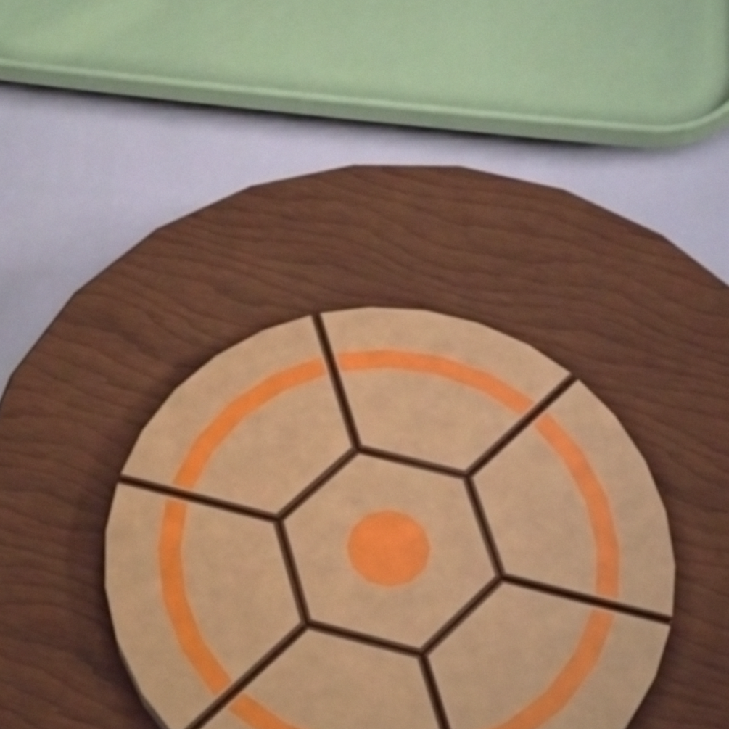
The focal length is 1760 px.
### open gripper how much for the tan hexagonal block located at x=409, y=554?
5.0 centimeters

